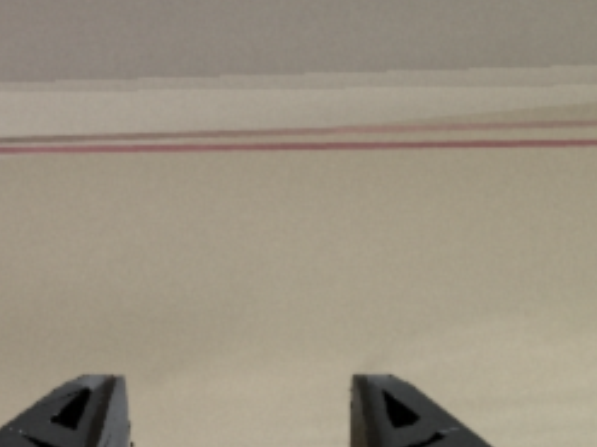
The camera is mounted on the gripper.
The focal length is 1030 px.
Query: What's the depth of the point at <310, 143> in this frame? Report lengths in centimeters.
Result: Roughly 8.7 cm from the viewpoint.
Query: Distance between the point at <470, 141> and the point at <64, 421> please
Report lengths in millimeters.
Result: Looks like 43 mm.
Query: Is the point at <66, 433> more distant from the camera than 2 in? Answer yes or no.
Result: yes
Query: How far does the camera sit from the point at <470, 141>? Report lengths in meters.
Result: 0.087 m or so.
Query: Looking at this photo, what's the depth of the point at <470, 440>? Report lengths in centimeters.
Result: It's about 8.7 cm away.
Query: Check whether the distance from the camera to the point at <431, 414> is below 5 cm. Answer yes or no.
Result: no
